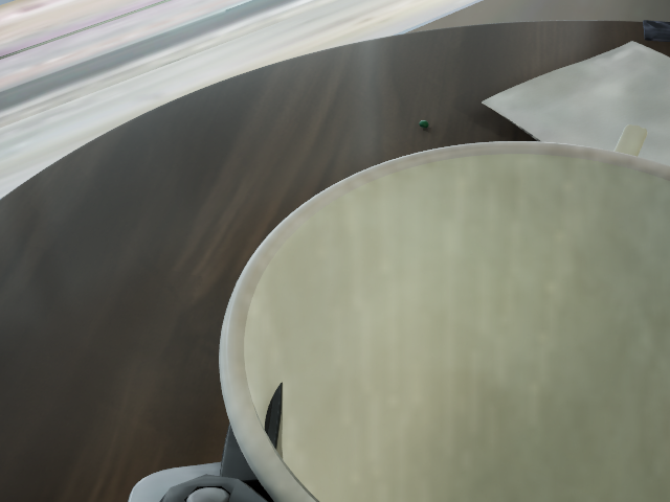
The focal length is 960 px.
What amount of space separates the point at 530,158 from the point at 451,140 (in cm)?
38.7

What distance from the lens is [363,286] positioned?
165 mm

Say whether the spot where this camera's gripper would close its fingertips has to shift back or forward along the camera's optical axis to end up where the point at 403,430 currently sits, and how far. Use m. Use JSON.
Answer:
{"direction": "forward", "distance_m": 0.023}

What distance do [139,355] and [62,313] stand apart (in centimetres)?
4.8

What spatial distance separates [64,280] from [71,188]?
0.075m

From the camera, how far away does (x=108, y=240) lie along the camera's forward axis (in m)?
0.481

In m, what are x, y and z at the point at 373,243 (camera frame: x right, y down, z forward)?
(0.006, -0.001, 0.162)

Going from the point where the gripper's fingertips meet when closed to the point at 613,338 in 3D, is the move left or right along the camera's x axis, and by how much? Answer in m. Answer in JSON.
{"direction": "right", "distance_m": 0.023}

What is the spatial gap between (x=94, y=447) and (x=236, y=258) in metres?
0.123

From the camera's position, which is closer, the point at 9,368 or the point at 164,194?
the point at 9,368

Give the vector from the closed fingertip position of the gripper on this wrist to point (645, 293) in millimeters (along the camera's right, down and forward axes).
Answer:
(26, -19, -2)

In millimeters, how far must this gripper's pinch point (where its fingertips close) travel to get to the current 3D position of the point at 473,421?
29

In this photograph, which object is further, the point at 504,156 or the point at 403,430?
the point at 403,430

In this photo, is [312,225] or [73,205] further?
[73,205]

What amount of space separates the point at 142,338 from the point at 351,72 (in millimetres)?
252

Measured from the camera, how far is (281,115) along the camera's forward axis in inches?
22.32

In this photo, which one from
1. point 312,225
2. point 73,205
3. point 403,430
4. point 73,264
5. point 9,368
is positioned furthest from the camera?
point 73,205

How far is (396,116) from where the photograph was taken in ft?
1.850

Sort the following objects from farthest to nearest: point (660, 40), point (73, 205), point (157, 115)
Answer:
point (660, 40) → point (157, 115) → point (73, 205)

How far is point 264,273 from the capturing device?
13.9 cm

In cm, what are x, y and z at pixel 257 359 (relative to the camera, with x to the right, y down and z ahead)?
(-1.1, 1.5, 13.6)

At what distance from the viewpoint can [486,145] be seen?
6.33 inches

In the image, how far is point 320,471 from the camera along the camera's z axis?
174 millimetres

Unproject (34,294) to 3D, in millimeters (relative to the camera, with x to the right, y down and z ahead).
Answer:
(-141, 20, 451)

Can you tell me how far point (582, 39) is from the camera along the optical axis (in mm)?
633

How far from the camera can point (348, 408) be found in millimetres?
177

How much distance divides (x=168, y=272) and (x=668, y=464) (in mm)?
319
